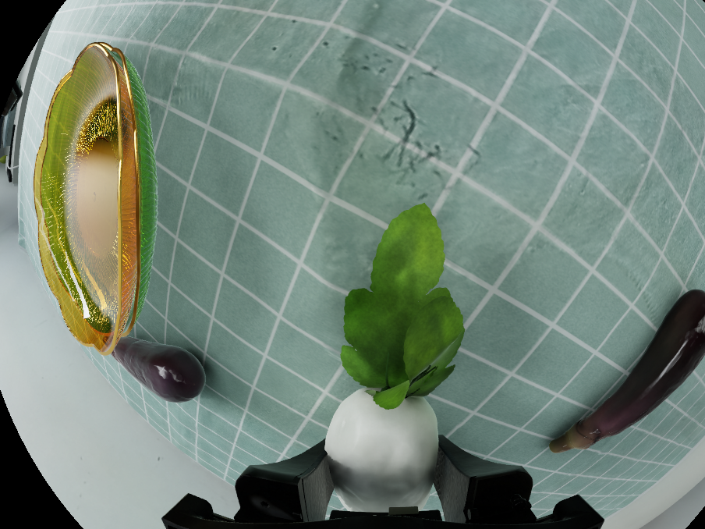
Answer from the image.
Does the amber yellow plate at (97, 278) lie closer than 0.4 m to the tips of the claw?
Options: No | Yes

Yes

